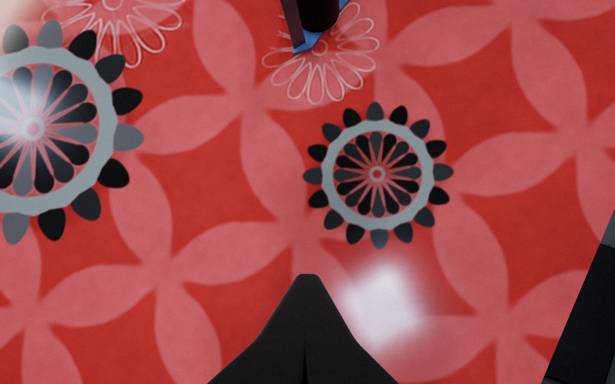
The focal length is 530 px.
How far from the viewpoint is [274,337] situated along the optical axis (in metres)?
0.080

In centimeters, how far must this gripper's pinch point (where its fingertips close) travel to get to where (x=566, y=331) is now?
72.4

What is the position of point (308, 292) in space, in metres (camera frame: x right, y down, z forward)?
(0.000, 0.019, 0.100)

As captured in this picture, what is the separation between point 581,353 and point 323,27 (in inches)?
26.39

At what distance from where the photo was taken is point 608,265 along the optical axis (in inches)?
28.82

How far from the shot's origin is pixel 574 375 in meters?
0.717

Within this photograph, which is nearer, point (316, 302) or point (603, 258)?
point (316, 302)

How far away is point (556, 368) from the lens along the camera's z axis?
28.36 inches

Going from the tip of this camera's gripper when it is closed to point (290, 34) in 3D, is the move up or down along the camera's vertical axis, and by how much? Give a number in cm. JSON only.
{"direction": "up", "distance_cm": 9.2}

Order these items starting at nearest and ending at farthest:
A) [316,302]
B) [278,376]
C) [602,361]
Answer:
[278,376], [316,302], [602,361]

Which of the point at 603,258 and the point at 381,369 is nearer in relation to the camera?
the point at 381,369

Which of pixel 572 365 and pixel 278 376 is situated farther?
pixel 572 365

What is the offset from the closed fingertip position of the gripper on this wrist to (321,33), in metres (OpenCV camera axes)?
(0.007, -0.097, 0.130)

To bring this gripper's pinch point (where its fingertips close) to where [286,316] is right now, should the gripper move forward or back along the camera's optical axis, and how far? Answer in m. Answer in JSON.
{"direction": "back", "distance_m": 0.028}

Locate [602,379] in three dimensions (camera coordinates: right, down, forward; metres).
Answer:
(0.396, 0.252, 0.713)

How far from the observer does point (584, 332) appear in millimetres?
723

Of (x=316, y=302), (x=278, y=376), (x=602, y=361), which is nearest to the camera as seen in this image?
(x=278, y=376)

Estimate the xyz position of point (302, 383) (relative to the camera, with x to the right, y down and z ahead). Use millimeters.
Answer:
(-1, 27, 74)

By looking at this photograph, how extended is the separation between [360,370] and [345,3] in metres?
0.210

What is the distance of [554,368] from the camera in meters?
0.721

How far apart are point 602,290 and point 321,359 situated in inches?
30.61

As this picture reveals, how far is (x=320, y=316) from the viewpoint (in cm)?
8.8

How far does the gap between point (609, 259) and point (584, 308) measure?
7.6cm

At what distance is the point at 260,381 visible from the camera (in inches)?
2.62

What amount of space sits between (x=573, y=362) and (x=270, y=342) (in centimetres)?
76.8

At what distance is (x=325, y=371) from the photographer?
69 mm
